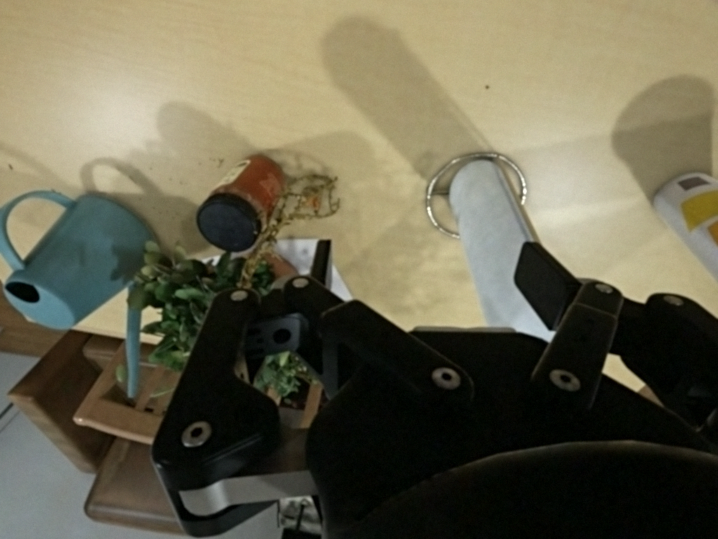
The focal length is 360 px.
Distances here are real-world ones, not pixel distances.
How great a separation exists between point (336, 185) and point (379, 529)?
1.602ft

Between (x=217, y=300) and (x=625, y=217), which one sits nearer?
(x=217, y=300)

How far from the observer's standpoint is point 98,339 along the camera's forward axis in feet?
4.624

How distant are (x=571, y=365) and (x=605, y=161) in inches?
18.85

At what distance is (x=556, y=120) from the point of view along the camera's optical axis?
0.424m

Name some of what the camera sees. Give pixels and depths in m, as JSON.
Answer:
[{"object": "paper towel holder", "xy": [534, 234], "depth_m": 0.314}, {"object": "potted green plant", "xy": [179, 300], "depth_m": 0.475}, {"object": "jar", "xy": [266, 177], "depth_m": 0.456}]

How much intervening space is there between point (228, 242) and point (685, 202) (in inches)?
21.43

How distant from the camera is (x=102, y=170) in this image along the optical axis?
1.747ft

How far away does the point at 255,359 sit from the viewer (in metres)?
0.116

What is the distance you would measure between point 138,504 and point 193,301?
1642mm

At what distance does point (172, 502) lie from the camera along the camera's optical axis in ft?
0.228

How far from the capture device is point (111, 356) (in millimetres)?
1379

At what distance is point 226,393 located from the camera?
0.251 feet

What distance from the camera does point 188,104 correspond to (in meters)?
0.459

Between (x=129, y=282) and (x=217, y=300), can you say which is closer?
(x=217, y=300)

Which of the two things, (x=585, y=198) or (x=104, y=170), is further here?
(x=104, y=170)

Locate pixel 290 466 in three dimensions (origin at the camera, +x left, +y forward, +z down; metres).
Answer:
(0.014, 0.071, 0.039)

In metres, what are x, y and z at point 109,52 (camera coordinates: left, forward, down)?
(0.303, 0.430, -0.262)
